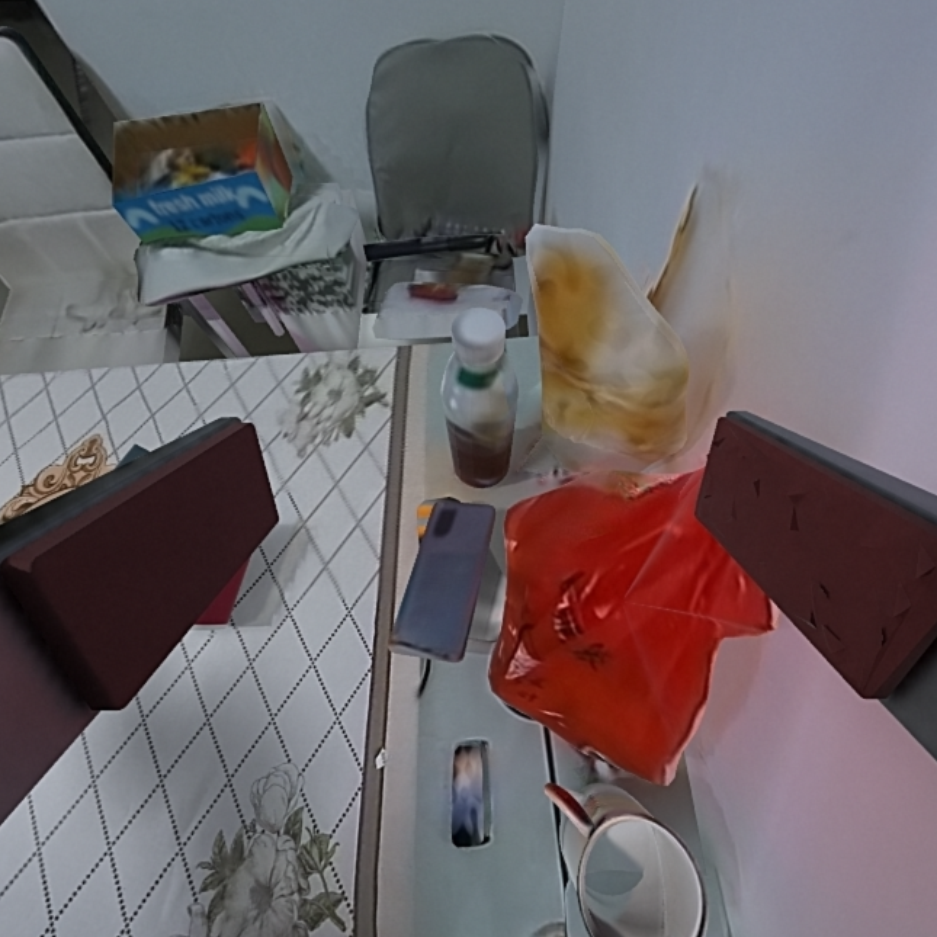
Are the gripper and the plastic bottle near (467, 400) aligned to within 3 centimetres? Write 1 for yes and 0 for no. 0
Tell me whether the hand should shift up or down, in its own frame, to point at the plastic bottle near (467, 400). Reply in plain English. The gripper should go down.
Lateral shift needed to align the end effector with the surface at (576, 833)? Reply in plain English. It comes to 8 centimetres to the right.
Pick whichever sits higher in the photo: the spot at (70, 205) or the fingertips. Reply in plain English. The spot at (70, 205) is higher in the photo.
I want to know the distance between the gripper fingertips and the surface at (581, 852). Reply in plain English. It's 37 centimetres.
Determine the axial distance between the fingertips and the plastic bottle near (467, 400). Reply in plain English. 28 centimetres from the fingertips.
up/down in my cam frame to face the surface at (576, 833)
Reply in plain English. Looks like down.
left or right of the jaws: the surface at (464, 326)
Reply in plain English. The answer is left.
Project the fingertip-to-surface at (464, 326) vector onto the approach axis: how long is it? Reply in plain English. 27 centimetres from the fingertips.
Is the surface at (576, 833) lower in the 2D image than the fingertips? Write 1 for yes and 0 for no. 1.
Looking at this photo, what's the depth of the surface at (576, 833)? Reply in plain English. Around 34 centimetres.
